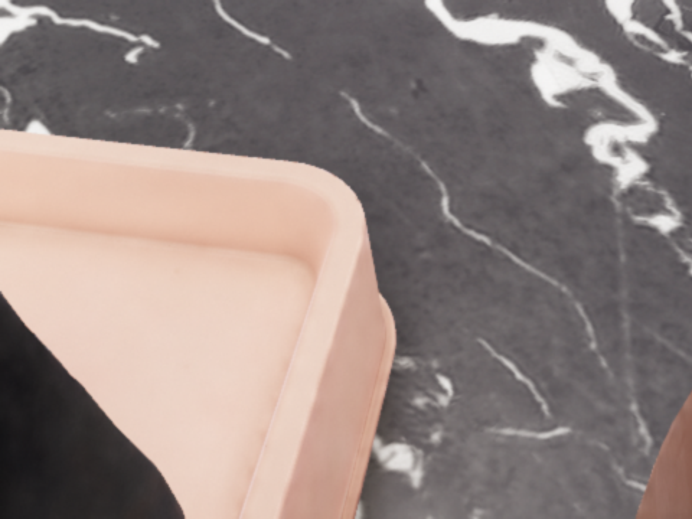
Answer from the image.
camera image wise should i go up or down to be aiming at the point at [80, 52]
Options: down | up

up

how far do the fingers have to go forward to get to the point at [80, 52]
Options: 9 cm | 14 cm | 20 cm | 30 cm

20 cm

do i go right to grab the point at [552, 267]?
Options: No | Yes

Yes

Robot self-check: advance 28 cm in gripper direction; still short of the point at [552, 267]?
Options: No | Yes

No

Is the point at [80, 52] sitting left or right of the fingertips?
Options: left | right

left

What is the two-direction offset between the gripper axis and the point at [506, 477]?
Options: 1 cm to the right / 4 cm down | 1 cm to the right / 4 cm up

1 cm to the right / 4 cm down

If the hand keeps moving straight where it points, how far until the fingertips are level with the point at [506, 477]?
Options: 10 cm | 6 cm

10 cm

